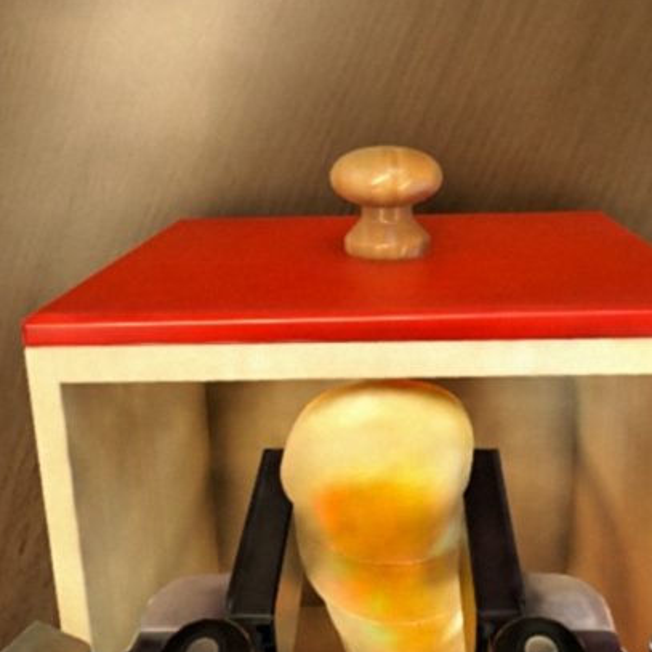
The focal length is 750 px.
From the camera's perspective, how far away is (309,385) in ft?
0.695

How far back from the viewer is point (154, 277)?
0.475 ft

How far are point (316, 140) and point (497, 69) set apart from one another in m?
0.053

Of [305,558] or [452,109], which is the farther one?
[452,109]

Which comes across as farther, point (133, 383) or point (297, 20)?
point (297, 20)

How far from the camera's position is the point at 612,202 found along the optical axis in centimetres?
20.3

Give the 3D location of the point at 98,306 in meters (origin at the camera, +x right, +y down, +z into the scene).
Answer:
(-0.037, -0.004, 0.128)

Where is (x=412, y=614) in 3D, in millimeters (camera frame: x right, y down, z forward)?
(16, 51, 139)

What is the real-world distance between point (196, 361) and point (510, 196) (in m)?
0.118

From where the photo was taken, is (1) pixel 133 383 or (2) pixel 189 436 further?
(2) pixel 189 436

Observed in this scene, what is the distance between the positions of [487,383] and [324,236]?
0.066 m

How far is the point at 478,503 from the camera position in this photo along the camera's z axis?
123 mm

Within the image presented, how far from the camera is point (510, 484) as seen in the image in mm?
216

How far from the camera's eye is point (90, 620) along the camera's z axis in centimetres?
14.0

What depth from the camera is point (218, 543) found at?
23.0 centimetres

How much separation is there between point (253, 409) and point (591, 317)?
0.121 m

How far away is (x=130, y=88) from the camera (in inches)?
8.09
